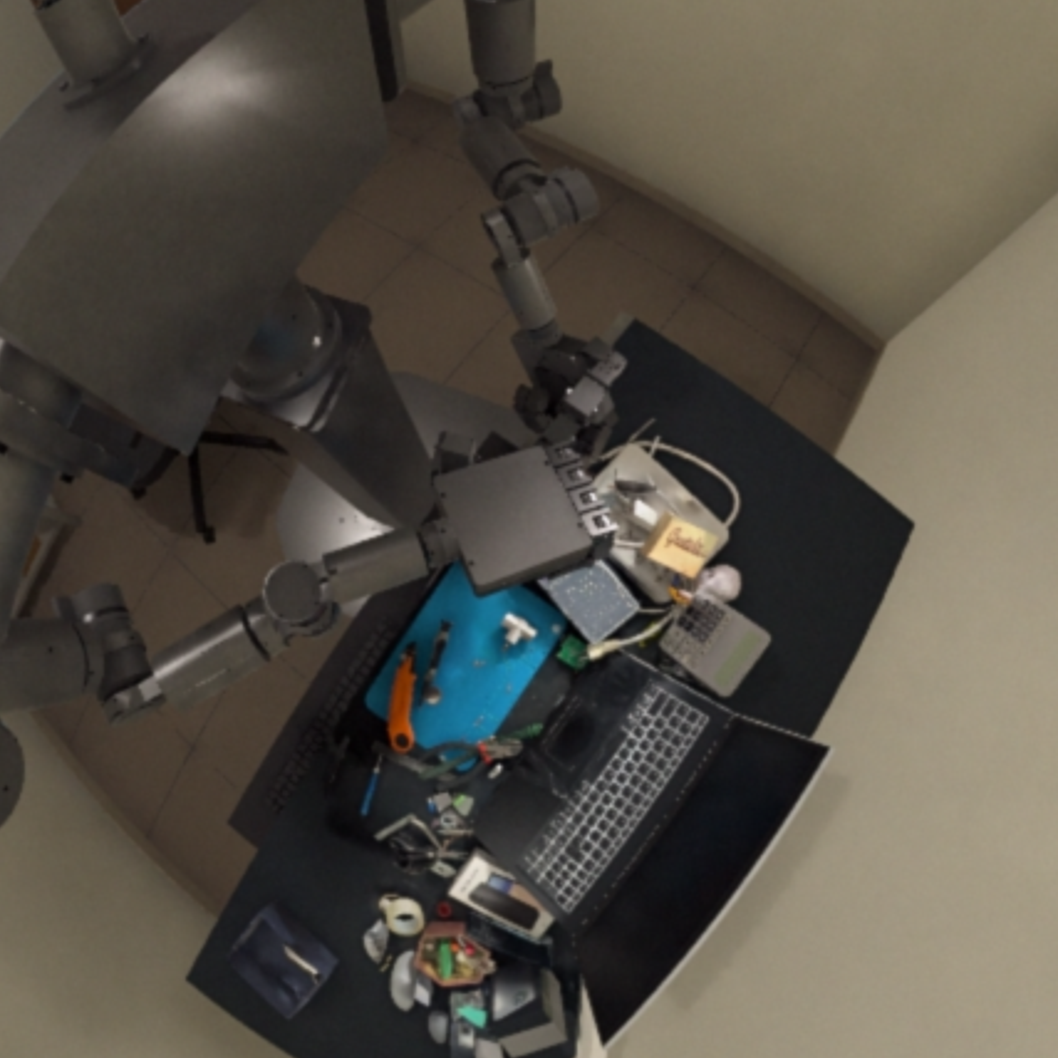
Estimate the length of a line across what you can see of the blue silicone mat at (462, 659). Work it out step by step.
Actual span ≈ 19.5 cm
Endpoints: (411, 625), (517, 696)
Apparent span = √((517 − 411)² + (696 − 625)²) = 128 px
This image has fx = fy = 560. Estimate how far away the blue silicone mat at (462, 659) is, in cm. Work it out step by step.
Depth = focal length × actual span ÷ apparent span = 560 × 19.5 ÷ 128 = 85.3 cm
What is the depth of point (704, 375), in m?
0.971
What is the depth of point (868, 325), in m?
1.873
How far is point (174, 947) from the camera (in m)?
0.922
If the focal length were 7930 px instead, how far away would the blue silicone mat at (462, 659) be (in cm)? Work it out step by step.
Depth = focal length × actual span ÷ apparent span = 7930 × 19.5 ÷ 128 = 1208.1 cm
